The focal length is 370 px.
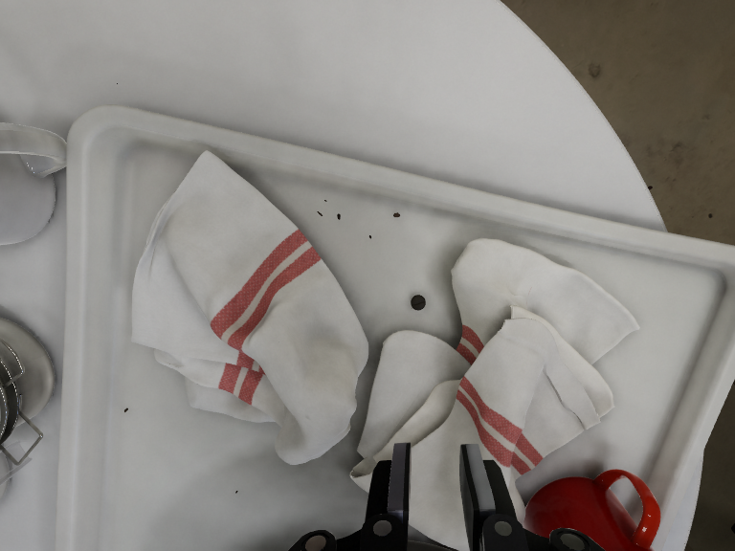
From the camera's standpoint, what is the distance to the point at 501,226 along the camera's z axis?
24.4 cm

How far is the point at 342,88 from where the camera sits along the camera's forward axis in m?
0.247

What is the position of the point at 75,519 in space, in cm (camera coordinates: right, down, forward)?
(-21.0, 17.9, 30.5)

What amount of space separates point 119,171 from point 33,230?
0.075 meters

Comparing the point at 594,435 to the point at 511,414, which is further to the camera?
the point at 594,435

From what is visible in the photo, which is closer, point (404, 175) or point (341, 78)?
point (404, 175)

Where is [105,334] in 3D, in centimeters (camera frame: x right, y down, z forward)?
(-17.8, 4.1, 28.7)

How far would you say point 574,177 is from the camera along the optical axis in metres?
0.239

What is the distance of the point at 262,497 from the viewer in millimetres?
312

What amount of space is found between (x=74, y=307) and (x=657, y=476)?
431mm

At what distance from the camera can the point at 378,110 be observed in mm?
247

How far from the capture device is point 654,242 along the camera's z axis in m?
0.212

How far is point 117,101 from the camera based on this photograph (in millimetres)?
266

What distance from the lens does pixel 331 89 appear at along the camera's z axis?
0.248m

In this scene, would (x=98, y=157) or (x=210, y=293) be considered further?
(x=98, y=157)

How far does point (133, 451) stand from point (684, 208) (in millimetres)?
1217

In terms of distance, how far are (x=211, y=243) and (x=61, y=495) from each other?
0.737 ft
